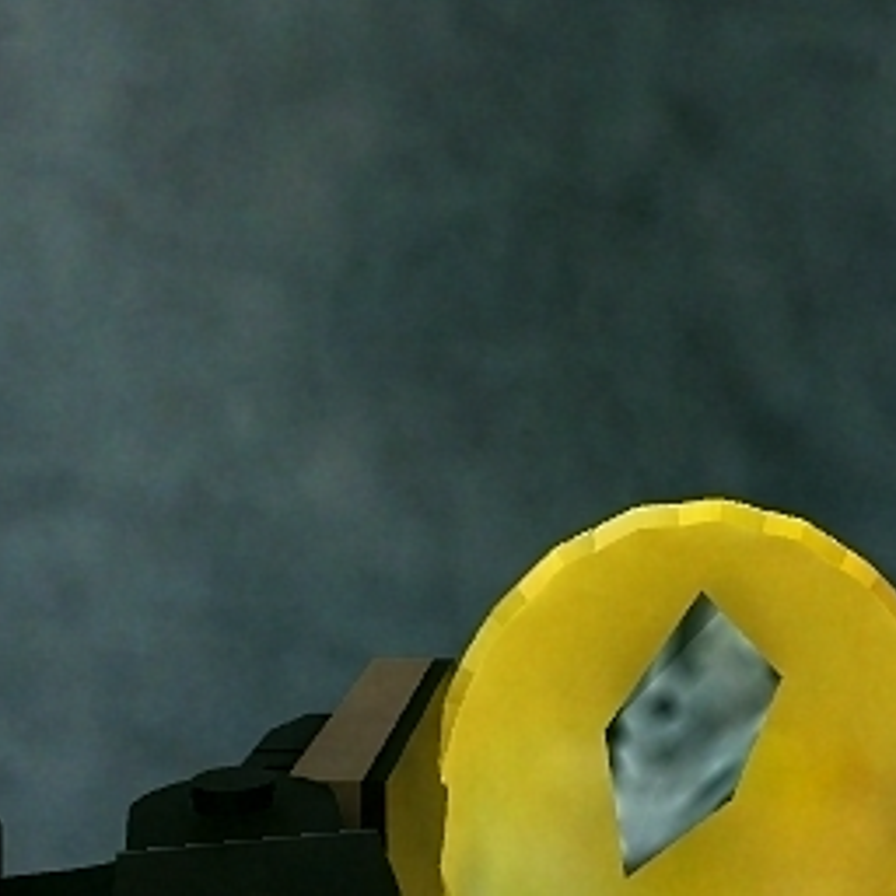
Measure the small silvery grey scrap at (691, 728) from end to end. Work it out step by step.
Physical size ≈ 2.1 cm
Opposite edges: (619, 834), (750, 644)
Size in the image = √((750 - 619)² + (834 - 644)²) = 231 px
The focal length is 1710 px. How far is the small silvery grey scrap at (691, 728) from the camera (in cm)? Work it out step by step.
Depth = focal length × physical size / size in the image = 1710 × 2.1 / 231 = 15.5 cm
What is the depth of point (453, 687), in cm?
13.6
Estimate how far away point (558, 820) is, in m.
0.15
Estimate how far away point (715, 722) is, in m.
0.15
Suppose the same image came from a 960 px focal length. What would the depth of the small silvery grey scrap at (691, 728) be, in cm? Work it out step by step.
Depth = focal length × physical size / size in the image = 960 × 2.1 / 231 = 8.7 cm
